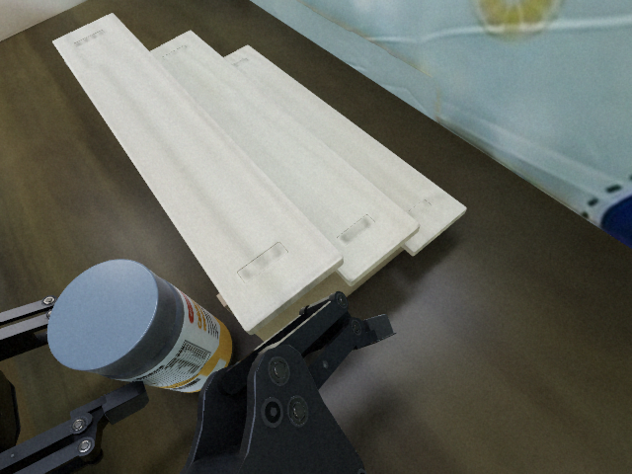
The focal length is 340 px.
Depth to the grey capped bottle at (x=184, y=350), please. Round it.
roughly 18 centimeters
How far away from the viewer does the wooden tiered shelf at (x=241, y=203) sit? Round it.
roughly 17 centimeters
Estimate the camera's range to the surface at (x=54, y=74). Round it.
roughly 47 centimeters
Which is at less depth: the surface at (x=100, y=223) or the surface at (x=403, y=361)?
the surface at (x=403, y=361)
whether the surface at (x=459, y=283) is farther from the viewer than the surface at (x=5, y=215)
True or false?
false
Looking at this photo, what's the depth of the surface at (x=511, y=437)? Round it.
roughly 21 centimeters
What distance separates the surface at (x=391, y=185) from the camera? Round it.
roughly 26 centimeters
